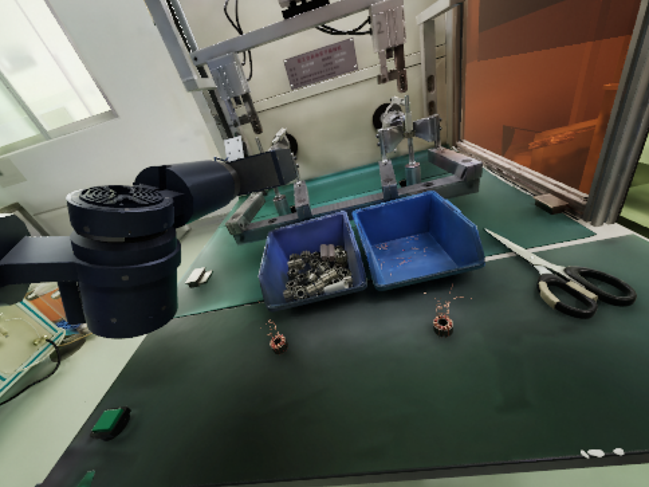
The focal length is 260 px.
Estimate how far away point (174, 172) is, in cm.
22.3
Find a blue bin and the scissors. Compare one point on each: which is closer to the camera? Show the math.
Blue bin: at (276, 246), depth ~ 39.6 cm
Scissors: at (583, 287), depth ~ 24.7 cm
Depths: 24.7 < 39.6
Closer: scissors
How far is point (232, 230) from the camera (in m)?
0.45
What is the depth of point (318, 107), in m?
0.65
